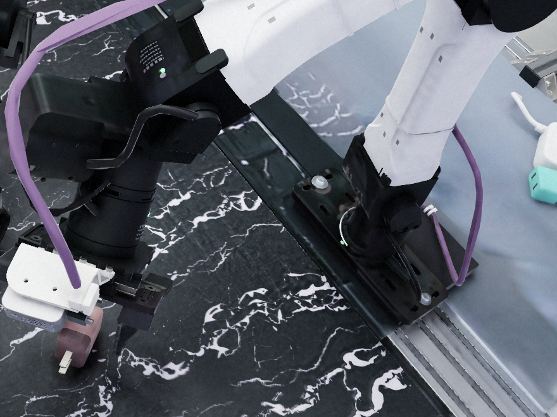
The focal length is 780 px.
deeper of the teal charger seen at (542, 180) and the spot at (458, 388): teal charger seen at (542, 180)
farther item, the spot at (233, 159) vs the spot at (94, 358): spot at (233, 159)
viewer distance to the spot at (45, 72) (centimeters): 90.6
the spot at (359, 356) camera range (centimeters): 78.8
estimated depth of the spot at (230, 347) (centimeters): 75.5
the spot at (292, 185) z distance from camera (centimeters): 90.9
direct distance the spot at (359, 356)–the teal charger seen at (542, 180) (centimeters): 37.2
